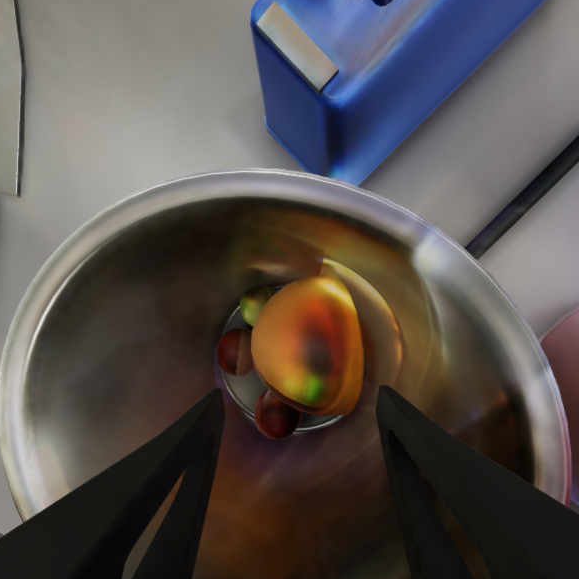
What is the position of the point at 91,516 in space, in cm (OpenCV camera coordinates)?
(-3.4, 3.9, 4.9)

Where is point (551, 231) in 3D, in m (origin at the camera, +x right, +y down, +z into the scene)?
(0.145, -0.032, 0.162)

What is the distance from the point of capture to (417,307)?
106 mm

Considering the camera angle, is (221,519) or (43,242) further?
(43,242)

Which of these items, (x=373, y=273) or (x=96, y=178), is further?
(x=96, y=178)

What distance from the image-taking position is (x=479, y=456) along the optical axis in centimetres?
6.1

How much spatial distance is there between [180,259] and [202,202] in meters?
0.042

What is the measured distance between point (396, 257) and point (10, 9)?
29.0cm

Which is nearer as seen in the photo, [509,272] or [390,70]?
[390,70]

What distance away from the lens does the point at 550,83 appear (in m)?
0.156

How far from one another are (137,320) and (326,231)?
9.6cm

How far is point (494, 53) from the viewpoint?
0.158 m

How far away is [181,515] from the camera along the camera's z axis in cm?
8.3

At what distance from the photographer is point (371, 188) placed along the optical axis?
174 millimetres

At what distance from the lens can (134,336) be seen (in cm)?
13.6

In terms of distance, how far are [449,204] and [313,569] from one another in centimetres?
19.6

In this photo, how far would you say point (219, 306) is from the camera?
0.180m

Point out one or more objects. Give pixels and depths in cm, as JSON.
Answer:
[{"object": "black marker pen", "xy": [479, 248], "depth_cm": 16.0}]
